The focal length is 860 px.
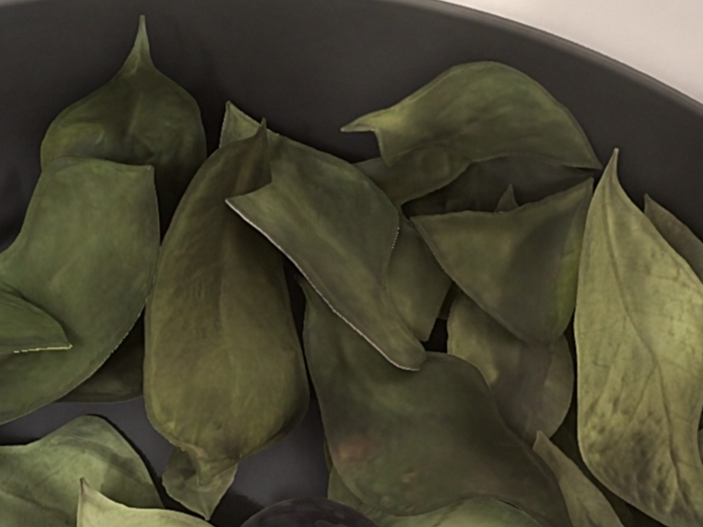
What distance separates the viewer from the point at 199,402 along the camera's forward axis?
0.101m

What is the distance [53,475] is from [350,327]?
4.4cm

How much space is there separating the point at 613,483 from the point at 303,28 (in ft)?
0.233

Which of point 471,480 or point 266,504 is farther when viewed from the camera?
point 266,504

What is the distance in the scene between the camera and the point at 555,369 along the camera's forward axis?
11.3cm

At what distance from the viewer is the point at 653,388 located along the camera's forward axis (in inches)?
4.57

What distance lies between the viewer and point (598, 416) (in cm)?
11.2

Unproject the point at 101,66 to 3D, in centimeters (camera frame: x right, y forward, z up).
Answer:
(-3.2, 10.9, 2.5)

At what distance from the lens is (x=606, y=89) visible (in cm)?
10.8

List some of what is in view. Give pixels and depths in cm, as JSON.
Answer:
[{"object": "loose leaf", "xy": [634, 431], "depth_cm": 11.4}]

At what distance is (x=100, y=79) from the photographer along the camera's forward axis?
0.363 feet

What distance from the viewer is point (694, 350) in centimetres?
11.7

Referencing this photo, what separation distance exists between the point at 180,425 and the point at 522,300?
0.047 meters

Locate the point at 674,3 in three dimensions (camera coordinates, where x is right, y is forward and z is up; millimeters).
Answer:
(57, 152, 46)

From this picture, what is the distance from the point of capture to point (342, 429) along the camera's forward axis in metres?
0.108

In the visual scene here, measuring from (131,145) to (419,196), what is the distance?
1.53 inches
